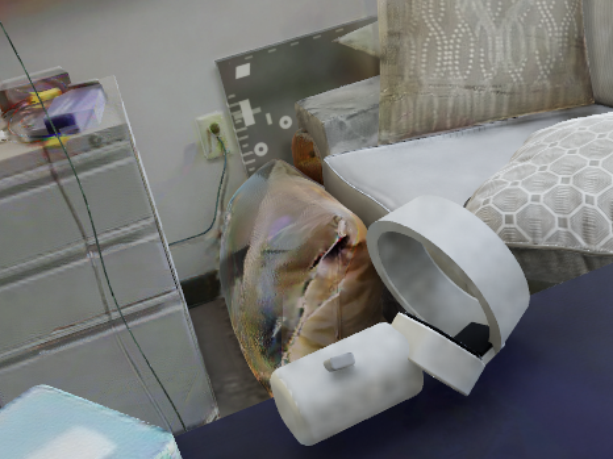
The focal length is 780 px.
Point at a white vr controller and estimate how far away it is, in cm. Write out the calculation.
Location: (332, 399)
Endpoints: (341, 431), (480, 219)
Span in the image = √((480 − 341)² + (431 − 219)²) = 254 px
True span ≈ 12.0 cm
Depth = focal length × true span ÷ span in the image = 780 × 12.0 ÷ 254 = 36.9 cm
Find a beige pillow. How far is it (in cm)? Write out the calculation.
Location: (513, 45)
Endpoints: (380, 47), (583, 27)
Span in the image = √((583 − 380)² + (47 − 27)²) = 204 px
True span ≈ 42.9 cm
Depth = focal length × true span ÷ span in the image = 780 × 42.9 ÷ 204 = 164.0 cm
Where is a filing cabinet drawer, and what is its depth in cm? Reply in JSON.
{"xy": [53, 203], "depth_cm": 136.6}
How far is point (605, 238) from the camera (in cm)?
91.6
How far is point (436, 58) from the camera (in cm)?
162.7
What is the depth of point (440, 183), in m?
1.423
